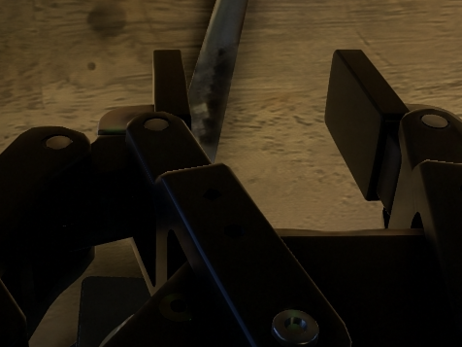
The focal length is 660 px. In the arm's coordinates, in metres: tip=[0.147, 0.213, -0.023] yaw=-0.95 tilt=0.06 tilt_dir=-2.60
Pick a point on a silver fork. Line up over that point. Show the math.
Silver fork: at (215, 48)
Going straight down, the gripper lands at: (228, 2)
Gap right in the image ≈ -0.003 m
Gap up in the image ≈ -0.018 m
Image right, in the arm's axes = (cos(yaw), sin(yaw)) = (cos(-0.95), sin(-0.95)) = (0.582, -0.813)
Image up, in the arm's axes = (-sin(yaw), cos(yaw)) = (0.813, 0.582)
Move = gap right × image right + gap up × image up = -0.003 × (0.582, -0.813) + (-0.018) × (0.813, 0.582) = (-0.016, -0.008) m
Goal = tip + move = (0.147, 0.213) + (-0.016, -0.008) = (0.131, 0.205) m
Length of the move = √((-0.016)² + (-0.008)²) = 0.018 m
Lined up before the move (within 0.02 m)? 0.018 < 0.02, so yes
